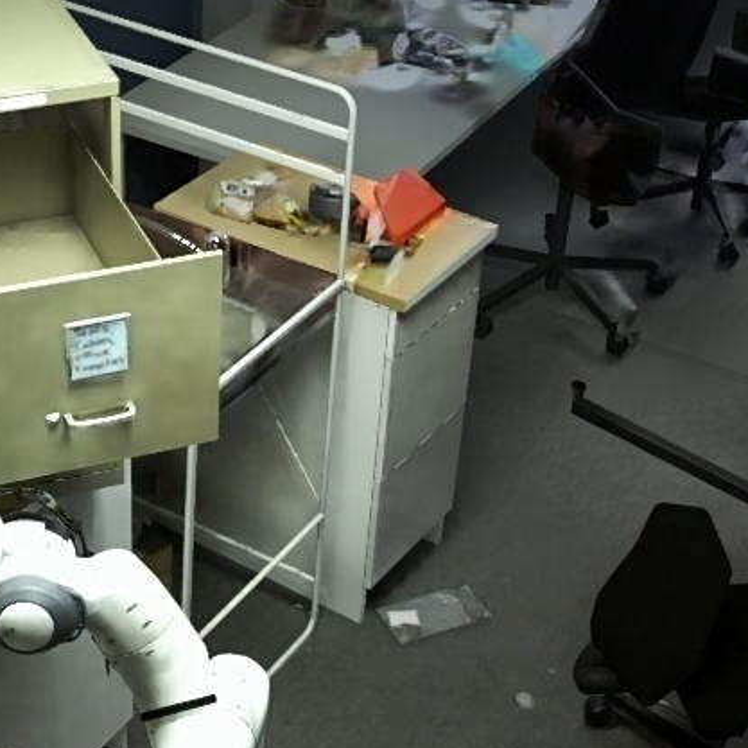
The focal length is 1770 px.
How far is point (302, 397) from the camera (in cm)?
391.6
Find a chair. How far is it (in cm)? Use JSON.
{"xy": [698, 648], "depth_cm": 324.3}
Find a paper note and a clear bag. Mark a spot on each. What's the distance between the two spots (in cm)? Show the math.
Paper note: pixel (94, 345), depth: about 229.9 cm
Clear bag: pixel (413, 619), depth: about 412.9 cm
Gap in the image plane: about 92.4 cm
Depth gap = 412.9 - 229.9 = 183.0 cm
Distance = sqrt(gap in the image plane^2 + depth gap^2) = sqrt(92.4^2 + 183.0^2) = 205.0 cm
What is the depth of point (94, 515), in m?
3.29
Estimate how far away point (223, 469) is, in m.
4.18
